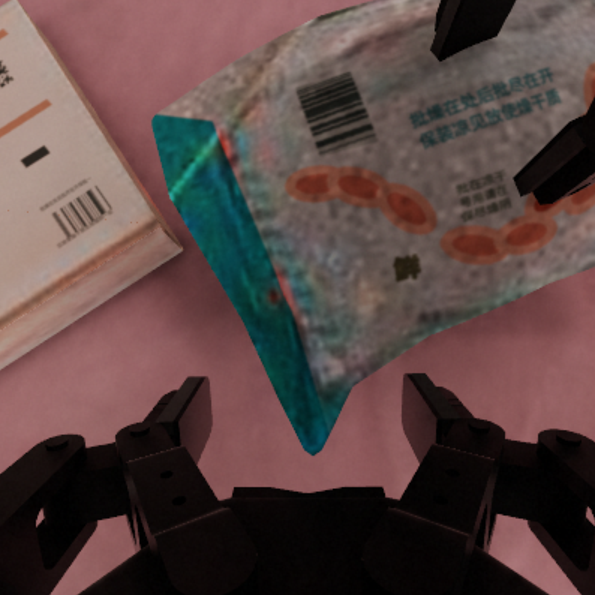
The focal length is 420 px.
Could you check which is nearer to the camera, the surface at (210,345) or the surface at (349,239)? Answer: surface at (349,239)
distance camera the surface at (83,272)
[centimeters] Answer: 21.6
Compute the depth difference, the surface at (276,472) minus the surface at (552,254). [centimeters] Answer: 8.0
